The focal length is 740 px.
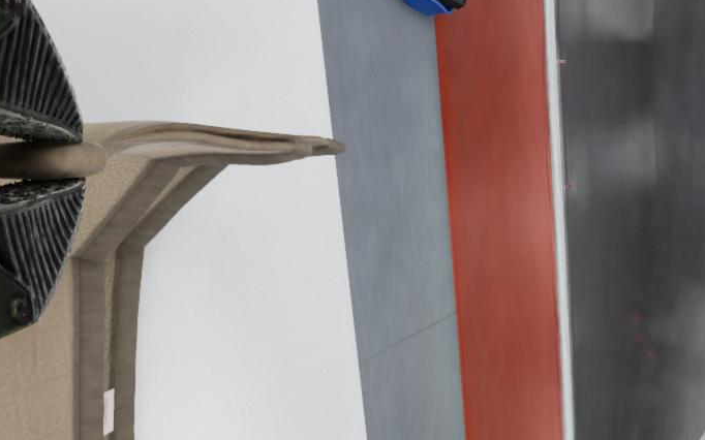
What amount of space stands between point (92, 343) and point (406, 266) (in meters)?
1.75

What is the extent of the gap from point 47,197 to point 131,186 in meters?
0.18

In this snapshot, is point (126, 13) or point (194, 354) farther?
point (194, 354)

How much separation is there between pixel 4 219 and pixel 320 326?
426 millimetres

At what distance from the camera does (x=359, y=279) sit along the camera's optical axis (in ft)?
6.34

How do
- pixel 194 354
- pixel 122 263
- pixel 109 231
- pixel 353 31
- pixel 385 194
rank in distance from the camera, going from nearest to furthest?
pixel 109 231 → pixel 122 263 → pixel 194 354 → pixel 353 31 → pixel 385 194

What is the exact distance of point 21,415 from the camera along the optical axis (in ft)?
1.19

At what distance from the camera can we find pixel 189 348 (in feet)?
1.51

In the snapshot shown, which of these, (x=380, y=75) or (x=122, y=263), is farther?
(x=380, y=75)

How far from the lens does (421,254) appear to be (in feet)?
7.13

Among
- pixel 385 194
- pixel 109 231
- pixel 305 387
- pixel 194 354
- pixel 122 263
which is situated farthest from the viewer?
pixel 385 194

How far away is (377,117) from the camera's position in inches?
78.10

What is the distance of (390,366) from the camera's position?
6.746 ft

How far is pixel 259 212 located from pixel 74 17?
175 mm

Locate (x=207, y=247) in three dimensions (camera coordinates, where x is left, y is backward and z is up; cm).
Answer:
(9.3, -46.8, -1.8)

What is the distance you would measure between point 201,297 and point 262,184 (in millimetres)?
91

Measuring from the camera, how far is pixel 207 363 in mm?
471

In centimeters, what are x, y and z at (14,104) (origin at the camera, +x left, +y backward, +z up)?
(7.0, -15.1, 2.4)

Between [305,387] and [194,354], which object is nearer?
[194,354]

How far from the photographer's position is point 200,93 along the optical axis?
1.510 ft

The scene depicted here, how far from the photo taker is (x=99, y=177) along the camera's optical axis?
0.33 metres

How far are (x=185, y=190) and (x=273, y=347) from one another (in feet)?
0.57

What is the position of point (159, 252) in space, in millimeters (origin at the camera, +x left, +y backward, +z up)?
(116, -439, -20)
